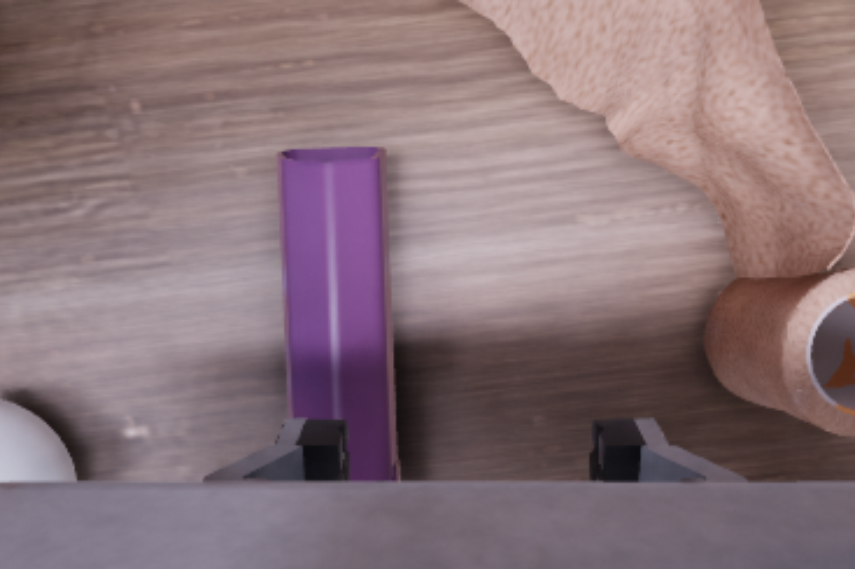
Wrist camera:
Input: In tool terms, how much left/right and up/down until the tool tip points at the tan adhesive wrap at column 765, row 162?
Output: 90 millimeters right, then 58 millimeters up.
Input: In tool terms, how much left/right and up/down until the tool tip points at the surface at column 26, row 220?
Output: 159 millimeters left, then 30 millimeters up.
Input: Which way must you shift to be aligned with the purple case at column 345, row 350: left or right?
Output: Left.
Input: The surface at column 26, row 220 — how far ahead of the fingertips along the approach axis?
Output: About 119 millimeters.
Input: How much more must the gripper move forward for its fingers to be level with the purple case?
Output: About 79 millimeters.
